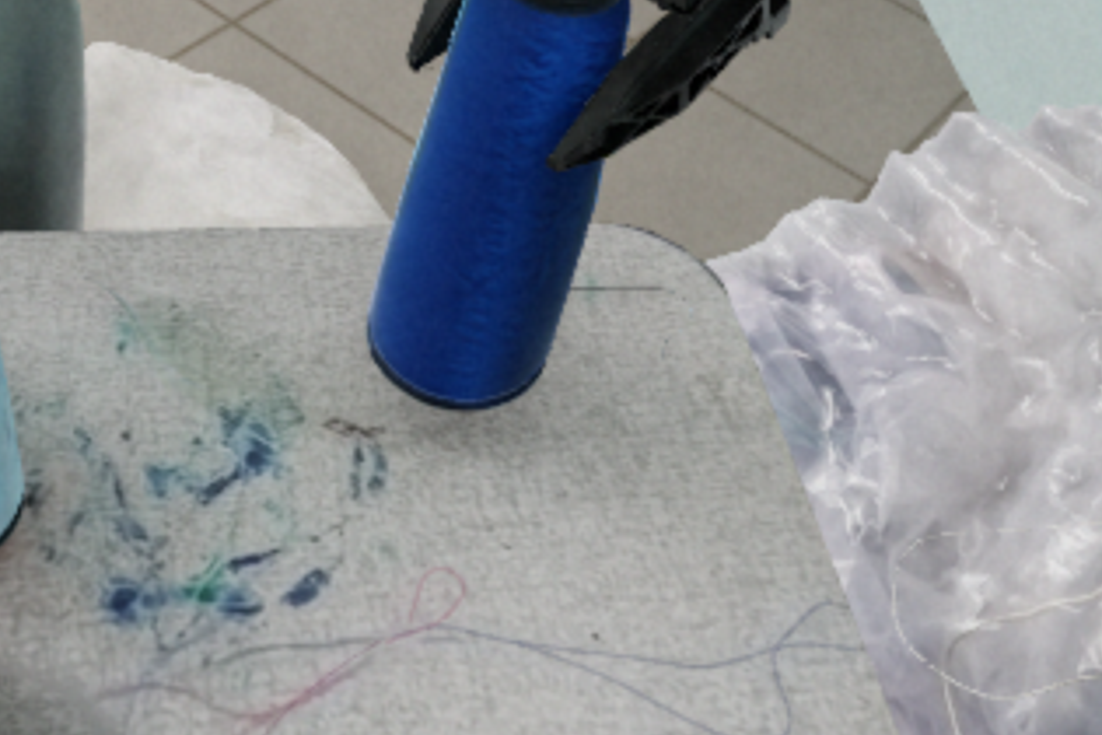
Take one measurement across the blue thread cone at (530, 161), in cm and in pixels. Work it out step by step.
Actual size ~ 5.6 cm
Endpoints: (421, 129), (601, 183)
Size in pixels = sqrt((601 - 421)**2 + (183 - 129)**2) = 188 px
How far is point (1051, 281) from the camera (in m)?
1.194
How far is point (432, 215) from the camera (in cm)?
48.5
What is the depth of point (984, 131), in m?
1.217
